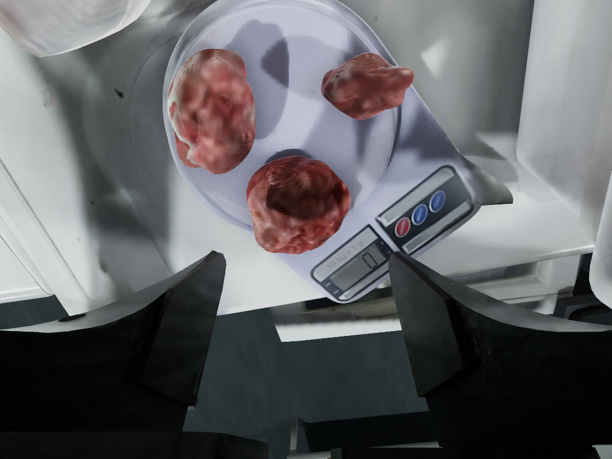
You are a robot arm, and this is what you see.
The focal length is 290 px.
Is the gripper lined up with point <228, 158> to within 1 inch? no
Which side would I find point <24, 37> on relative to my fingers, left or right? left
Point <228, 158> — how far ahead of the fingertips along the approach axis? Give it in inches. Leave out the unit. 1.7
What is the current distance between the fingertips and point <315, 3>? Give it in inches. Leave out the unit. 5.5
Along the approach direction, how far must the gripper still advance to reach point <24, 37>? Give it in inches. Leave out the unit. 2.2
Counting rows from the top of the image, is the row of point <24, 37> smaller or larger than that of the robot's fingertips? smaller
